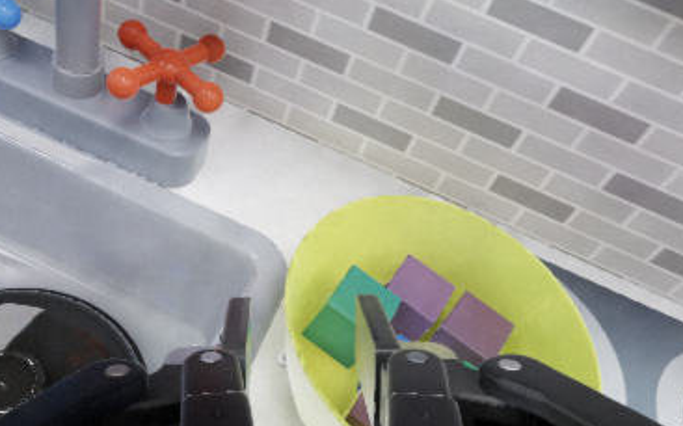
<question>How far away does the spot at (8, 359) sit from the point where this was shot? Roughly is fine.</question>
<answer>10 inches</answer>
<question>How much is the distance from the spot at (441, 92) to the spot at (430, 138)? Roughly is fine.</question>
<answer>1 inch</answer>
<question>What's the camera depth reading for the spot at (535, 346)? Roughly is fine.</question>
<answer>10 inches</answer>
<question>Please determine how far apart the spot at (8, 359) and the spot at (522, 123) are. Roughly is fine.</question>
<answer>10 inches</answer>
<question>In three-dimensional space, how far apart are the spot at (535, 346) and the spot at (386, 159)? Roughly is fine.</question>
<answer>5 inches</answer>
<question>Give me the range from the camera to the spot at (522, 123). Roughly is fine.</question>
<answer>12 inches</answer>
<question>What depth does the camera see the spot at (386, 159) at? Roughly is fine.</question>
<answer>13 inches</answer>
